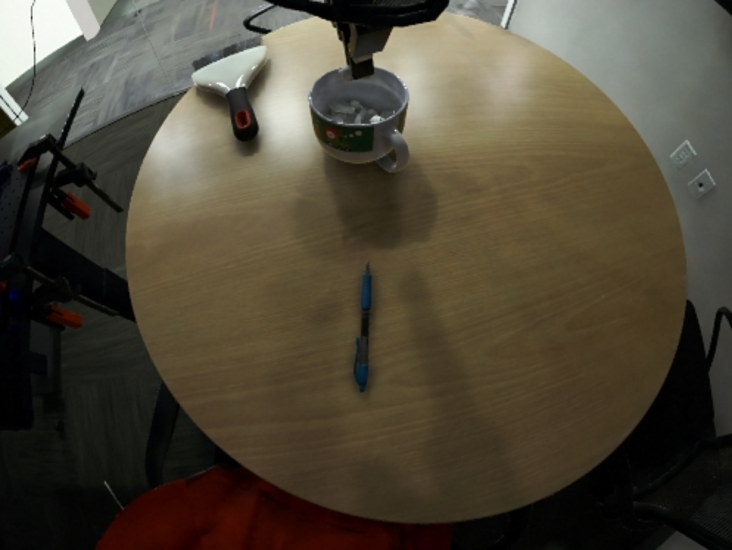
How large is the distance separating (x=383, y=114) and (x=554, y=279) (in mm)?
310

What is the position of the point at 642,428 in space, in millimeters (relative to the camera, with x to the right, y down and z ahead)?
(622, 355, 533)

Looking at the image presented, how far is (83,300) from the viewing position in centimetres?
39.5

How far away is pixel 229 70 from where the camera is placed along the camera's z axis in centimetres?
46.5

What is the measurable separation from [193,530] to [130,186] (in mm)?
1558

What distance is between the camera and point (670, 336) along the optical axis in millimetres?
345

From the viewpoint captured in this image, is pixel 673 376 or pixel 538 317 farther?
pixel 673 376

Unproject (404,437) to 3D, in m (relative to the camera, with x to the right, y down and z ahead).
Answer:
(0.037, 0.165, 0.317)

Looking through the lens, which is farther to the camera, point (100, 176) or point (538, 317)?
point (100, 176)

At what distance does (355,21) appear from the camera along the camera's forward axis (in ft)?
0.33

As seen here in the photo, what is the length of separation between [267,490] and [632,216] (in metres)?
0.64

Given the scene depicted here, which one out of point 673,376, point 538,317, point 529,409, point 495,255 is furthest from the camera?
point 673,376

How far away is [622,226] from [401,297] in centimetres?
36.1

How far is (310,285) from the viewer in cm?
37.3

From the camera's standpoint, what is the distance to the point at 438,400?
0.33m

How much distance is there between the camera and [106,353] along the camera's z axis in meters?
1.04

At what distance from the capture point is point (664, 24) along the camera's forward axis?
0.65 meters
